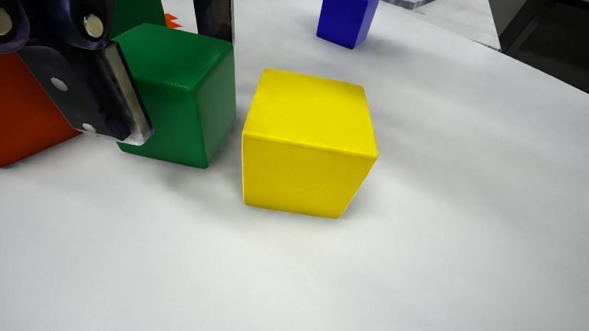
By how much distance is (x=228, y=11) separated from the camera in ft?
0.438

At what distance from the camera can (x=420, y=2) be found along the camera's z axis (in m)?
0.507

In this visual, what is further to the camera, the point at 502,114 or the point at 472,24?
the point at 472,24

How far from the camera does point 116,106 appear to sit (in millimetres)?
76

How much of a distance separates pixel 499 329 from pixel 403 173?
0.084 m

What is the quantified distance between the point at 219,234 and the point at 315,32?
280mm

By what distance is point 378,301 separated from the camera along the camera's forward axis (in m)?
0.097

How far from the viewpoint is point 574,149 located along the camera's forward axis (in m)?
0.200

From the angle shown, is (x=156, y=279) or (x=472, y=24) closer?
(x=156, y=279)

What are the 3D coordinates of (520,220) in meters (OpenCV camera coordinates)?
(0.134, 0.033, 0.138)

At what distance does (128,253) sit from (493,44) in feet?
1.894

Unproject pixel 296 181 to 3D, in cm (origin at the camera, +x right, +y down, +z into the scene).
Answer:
(0.1, 0.7, 9.6)

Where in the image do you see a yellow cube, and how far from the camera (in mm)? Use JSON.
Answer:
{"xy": [310, 116], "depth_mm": 90}

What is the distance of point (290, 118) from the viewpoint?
87 millimetres

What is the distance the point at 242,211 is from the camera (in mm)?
114

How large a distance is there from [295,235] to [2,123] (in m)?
0.139

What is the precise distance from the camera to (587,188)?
0.167 meters
